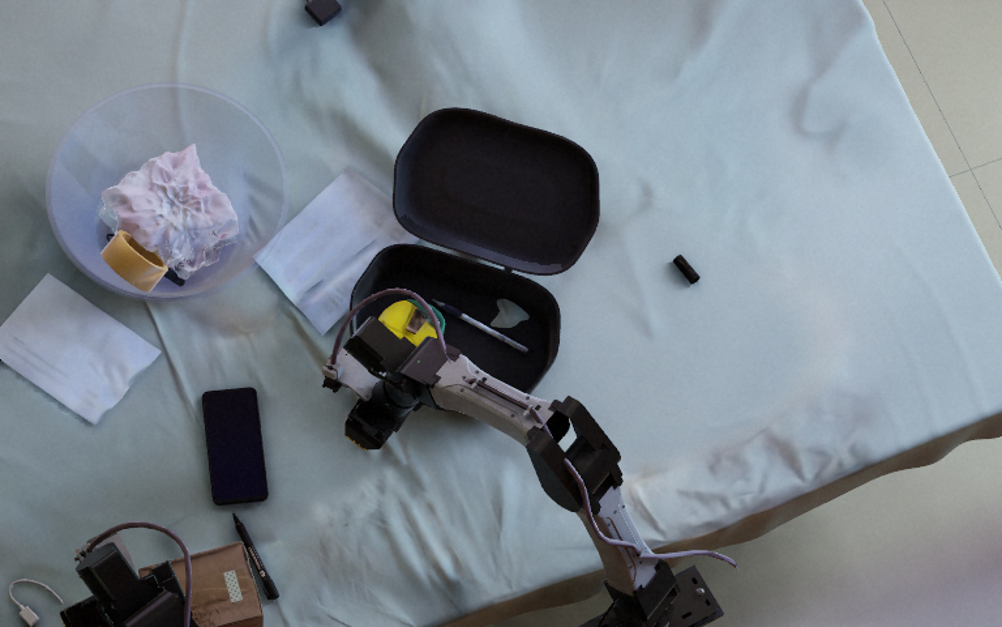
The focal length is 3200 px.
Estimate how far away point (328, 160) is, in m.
4.667
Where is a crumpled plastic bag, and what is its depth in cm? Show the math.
Position in the image: (163, 205)
Edges: (140, 169), (201, 266)
Span in the image = √((201 - 140)² + (266 - 169)²) = 115 px
Real span ≈ 16.3 cm
Distance = focal length × real span / span in the image = 3200 × 16.3 / 115 = 453.6 cm
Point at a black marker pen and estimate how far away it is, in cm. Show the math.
Position in the image: (252, 554)
Edges: (237, 516), (274, 599)
Span in the image = √((274 - 237)² + (599 - 516)²) = 91 px
Real span ≈ 13.2 cm
Distance = focal length × real span / span in the image = 3200 × 13.2 / 91 = 464.2 cm
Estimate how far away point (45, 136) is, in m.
4.642
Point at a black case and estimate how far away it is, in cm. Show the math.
Position in the image: (444, 193)
Edges: (394, 214), (564, 271)
Span in the image = √((564 - 394)² + (271 - 214)²) = 179 px
Real span ≈ 25.4 cm
Distance = focal length × real span / span in the image = 3200 × 25.4 / 179 = 454.1 cm
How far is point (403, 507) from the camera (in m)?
4.461
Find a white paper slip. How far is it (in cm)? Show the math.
Position in the image: (43, 328)
Edges: (15, 310), (128, 389)
Span in the image = √((128 - 15)² + (389 - 310)²) = 138 px
Real span ≈ 20.1 cm
Distance = focal length × real span / span in the image = 3200 × 20.1 / 138 = 466.1 cm
